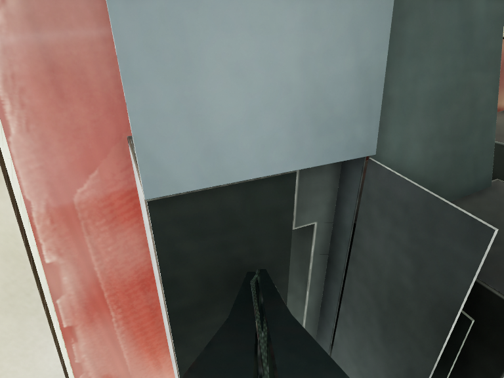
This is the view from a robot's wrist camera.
Prompt: Tell me the horizontal and vertical moves to align the end effector with the spot at column 493, row 116.
Response: right: 13.5 cm / up: 4.7 cm

Prompt: Would you say the end effector should go up or down, in its camera view, to point directly at the spot at column 311, row 306?
Response: down

Prompt: How far left/right, up/down and in/out from the fingertips is the spot at column 346, row 186?
Response: right: 4.3 cm / up: 2.2 cm / forward: 4.5 cm

Prompt: does the gripper need to shift left to line up with the spot at column 311, row 306
Reply YES or NO.
Response: NO

